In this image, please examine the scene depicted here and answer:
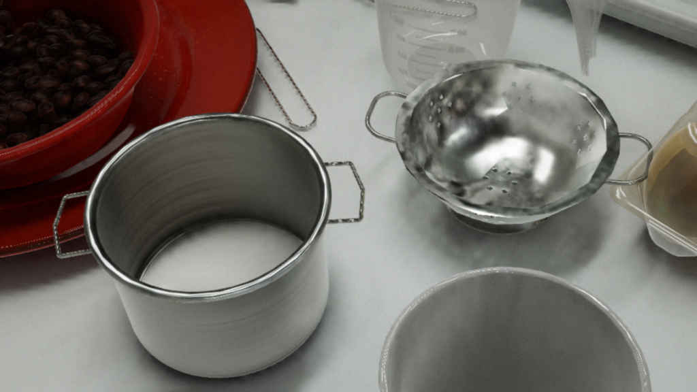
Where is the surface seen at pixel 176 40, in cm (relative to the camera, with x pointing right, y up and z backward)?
(-9.7, 8.8, -52.6)

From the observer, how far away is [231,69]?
0.488 metres

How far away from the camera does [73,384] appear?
391 mm

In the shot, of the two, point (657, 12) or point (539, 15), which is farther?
point (539, 15)

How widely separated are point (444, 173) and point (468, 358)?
12.7 cm

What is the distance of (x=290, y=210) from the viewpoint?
0.429 m

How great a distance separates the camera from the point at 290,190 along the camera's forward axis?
0.416 meters

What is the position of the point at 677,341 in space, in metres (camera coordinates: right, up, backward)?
(0.139, -0.062, -0.394)

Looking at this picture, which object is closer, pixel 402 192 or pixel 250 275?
pixel 250 275

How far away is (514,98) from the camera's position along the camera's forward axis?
460 mm

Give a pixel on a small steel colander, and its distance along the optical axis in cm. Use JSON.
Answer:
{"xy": [455, 168], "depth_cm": 45.2}

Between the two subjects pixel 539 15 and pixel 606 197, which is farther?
pixel 539 15

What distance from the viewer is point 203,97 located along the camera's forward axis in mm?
479

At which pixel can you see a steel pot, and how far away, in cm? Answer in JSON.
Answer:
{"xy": [239, 192], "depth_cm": 43.3}

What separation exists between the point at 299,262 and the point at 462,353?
69mm

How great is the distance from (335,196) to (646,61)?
7.64 inches

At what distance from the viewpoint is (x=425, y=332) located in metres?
0.312

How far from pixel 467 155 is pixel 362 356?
12.0 centimetres

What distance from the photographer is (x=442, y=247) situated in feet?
1.416
